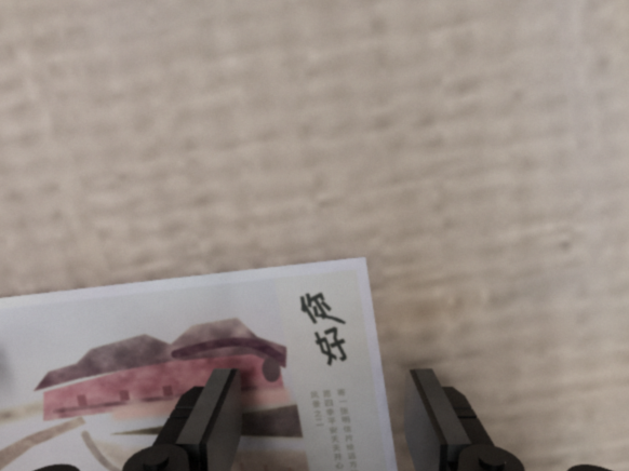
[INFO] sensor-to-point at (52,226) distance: 0.143 m
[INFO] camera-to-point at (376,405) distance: 0.144 m
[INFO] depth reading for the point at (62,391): 0.151 m
